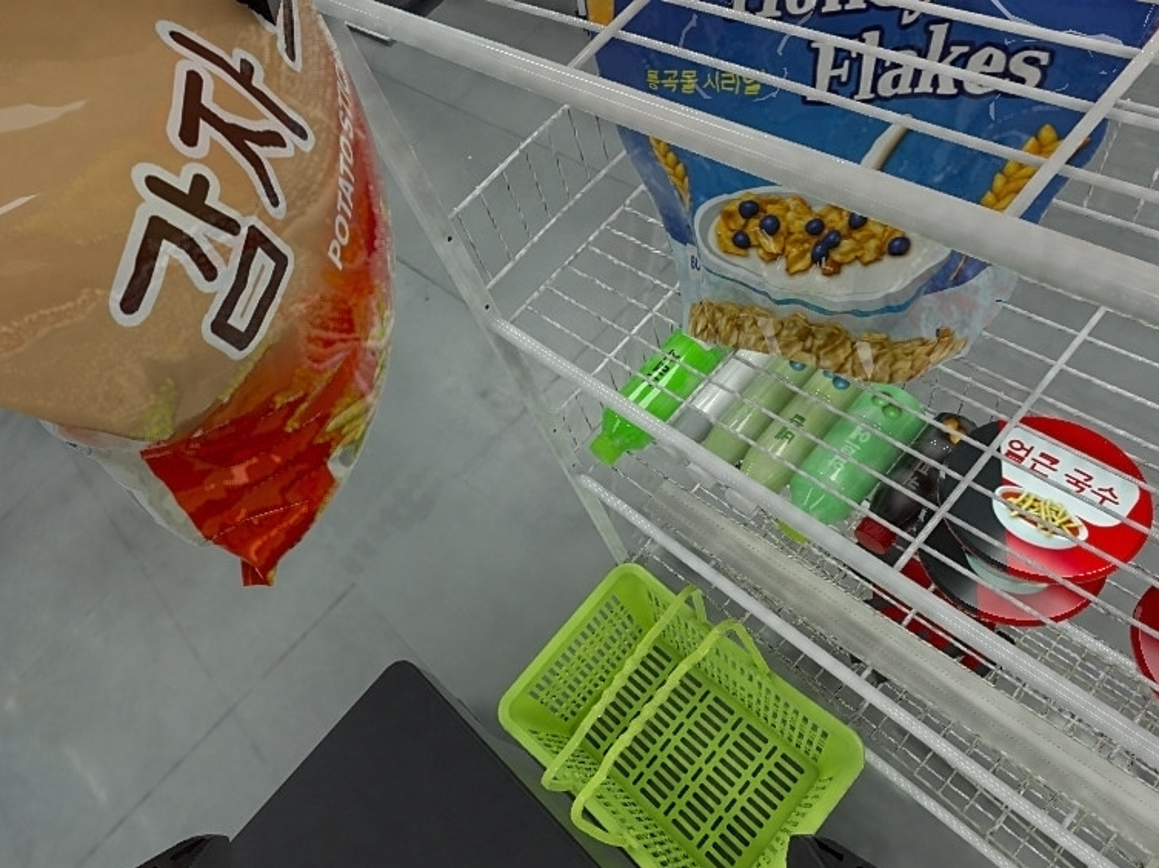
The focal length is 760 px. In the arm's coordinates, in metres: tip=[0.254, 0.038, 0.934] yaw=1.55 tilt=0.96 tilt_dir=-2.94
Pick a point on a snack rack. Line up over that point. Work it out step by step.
Snack rack: pixel (1079, 273)
Going straight down, the gripper lands at: (761, 855)
Error right in the picture ≈ 0.134 m
Error up in the picture ≈ 0.103 m
Picture right, in the arm's axes = (cos(yaw), sin(yaw)) = (cos(1.55), sin(1.55)) = (0.021, 1.000)
Picture up, in the arm's axes = (-sin(yaw), cos(yaw)) = (-1.000, 0.021)
Move = error right × picture right + error up × picture up = 0.134 × (0.021, 1.000) + 0.103 × (-1.000, 0.021) = (-0.100, 0.136) m
Target = tip + move = (0.254, 0.038) + (-0.100, 0.136) = (0.154, 0.174) m
Length of the move = √((-0.100)² + 0.136²) = 0.169 m
Already lined up (within 0.02 m)? 0.169 ≥ 0.02, so no
